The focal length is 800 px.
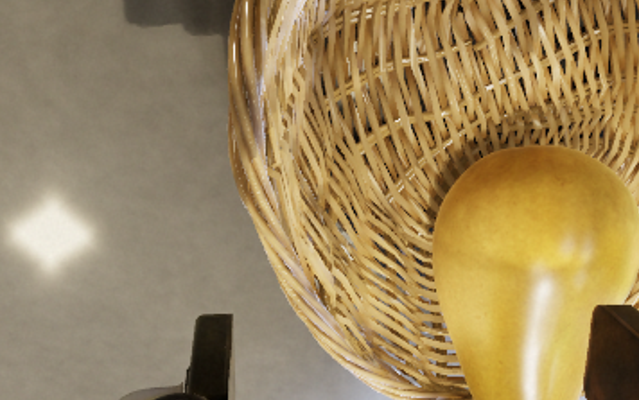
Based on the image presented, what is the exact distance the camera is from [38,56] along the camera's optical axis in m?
0.222

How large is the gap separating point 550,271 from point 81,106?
0.480 feet

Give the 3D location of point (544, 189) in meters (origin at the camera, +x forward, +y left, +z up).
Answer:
(0.241, -0.066, 0.003)

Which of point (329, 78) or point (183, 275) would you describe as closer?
point (329, 78)

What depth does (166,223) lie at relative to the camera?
27.0 centimetres

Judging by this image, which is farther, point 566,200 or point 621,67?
point 621,67

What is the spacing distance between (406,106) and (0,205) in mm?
135

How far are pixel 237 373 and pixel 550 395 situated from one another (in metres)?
0.132

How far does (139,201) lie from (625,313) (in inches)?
6.27

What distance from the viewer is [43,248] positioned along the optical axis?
26.2cm

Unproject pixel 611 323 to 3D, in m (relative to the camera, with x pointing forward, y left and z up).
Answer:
(0.156, -0.056, -0.024)

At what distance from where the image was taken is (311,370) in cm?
33.9

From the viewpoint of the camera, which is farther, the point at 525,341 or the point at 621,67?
the point at 621,67

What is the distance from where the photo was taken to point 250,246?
0.939 ft

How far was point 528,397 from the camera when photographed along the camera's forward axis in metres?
0.251

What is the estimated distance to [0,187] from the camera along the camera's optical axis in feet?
0.799

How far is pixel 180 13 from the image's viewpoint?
0.226m
